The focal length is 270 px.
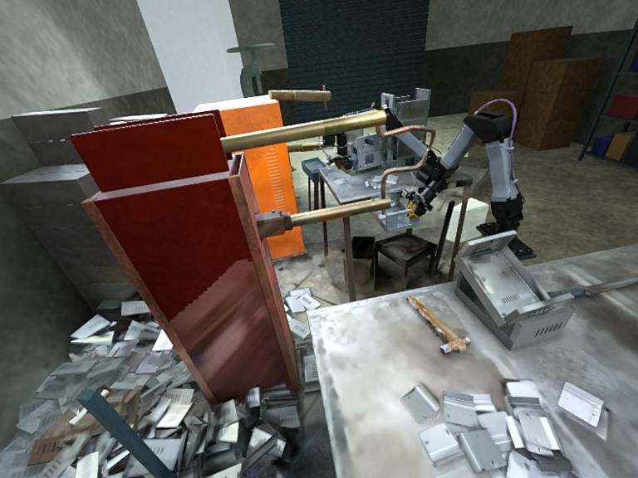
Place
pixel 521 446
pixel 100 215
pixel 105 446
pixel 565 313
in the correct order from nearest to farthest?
1. pixel 521 446
2. pixel 565 313
3. pixel 100 215
4. pixel 105 446

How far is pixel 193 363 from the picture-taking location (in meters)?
1.136

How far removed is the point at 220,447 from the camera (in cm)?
114.7

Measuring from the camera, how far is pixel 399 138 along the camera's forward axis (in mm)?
1371

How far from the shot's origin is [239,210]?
82.4 cm

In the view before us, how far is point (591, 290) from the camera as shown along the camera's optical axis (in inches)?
31.00

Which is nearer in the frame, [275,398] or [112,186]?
[112,186]

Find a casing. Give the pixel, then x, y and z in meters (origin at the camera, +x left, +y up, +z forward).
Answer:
(490, 277), at (-0.489, -0.110, 0.777)

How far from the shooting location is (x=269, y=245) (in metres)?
2.122

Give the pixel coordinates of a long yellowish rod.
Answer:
(253, 141)

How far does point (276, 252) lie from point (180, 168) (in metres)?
1.416

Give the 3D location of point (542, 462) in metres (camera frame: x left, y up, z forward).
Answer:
(-0.392, -0.392, 0.478)

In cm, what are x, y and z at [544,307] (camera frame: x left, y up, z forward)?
(-52.4, -15.9, 63.4)

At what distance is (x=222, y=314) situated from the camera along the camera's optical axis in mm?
1031

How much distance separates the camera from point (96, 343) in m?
1.469

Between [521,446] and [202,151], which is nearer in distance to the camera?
[521,446]

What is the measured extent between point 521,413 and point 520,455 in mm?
80

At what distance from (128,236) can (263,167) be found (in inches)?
44.09

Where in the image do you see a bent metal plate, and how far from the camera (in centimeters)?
(549, 436), 51.4 centimeters

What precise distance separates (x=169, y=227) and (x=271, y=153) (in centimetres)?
109.8
